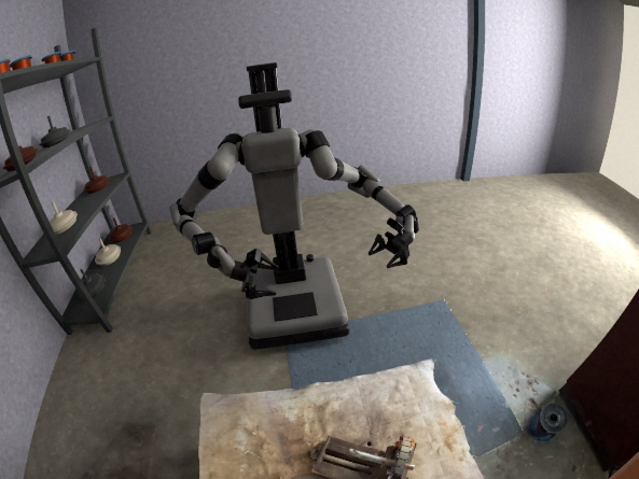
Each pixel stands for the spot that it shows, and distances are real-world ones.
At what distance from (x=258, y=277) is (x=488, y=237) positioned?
1.702 metres

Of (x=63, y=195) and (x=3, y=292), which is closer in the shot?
(x=3, y=292)

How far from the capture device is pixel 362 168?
123.1 centimetres

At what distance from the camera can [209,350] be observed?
1398 mm

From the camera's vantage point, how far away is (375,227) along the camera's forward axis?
2.230 metres

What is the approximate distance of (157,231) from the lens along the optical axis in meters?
2.382

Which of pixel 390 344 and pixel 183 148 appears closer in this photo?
pixel 390 344

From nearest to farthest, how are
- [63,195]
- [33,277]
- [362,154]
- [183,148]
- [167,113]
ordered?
1. [33,277]
2. [63,195]
3. [167,113]
4. [183,148]
5. [362,154]

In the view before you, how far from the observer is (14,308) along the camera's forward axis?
1.004 m

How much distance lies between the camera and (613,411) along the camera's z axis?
0.649 m

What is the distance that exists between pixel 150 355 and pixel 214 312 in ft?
1.484

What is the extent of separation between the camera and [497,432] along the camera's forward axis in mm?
926

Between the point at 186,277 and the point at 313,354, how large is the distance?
104.3 cm

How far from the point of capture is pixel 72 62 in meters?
1.164

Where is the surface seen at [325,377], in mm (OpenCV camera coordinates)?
(31, 620, 1259)

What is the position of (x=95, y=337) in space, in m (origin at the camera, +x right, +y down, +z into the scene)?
(-1.384, 0.599, 1.431)

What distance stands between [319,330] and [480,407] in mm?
829
